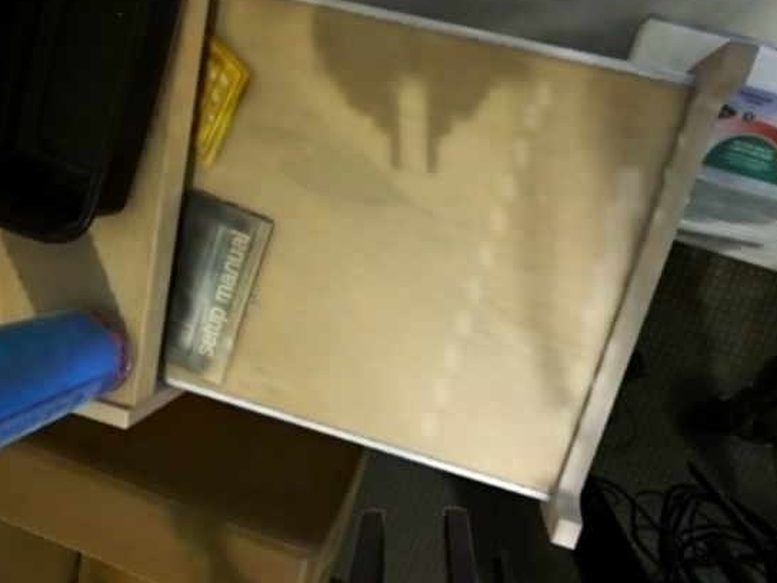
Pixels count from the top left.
Calculate the gripper-frame translation, excluding approach, that aligns the gripper with the blue can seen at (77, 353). I need it in cm. Tell me briefly.

Go 23.6 cm left and 1.5 cm up.

Which way, and how far, should the hand shift sideways to be centered on the open top drawer seen at (509, 190)? I need it in cm. Tell me briefly.

7.1 cm right or so.

Left/right offset of point (156, 545) with respect to the end effector? I need it in cm. Tell me briefly.

26.1 cm left or so.

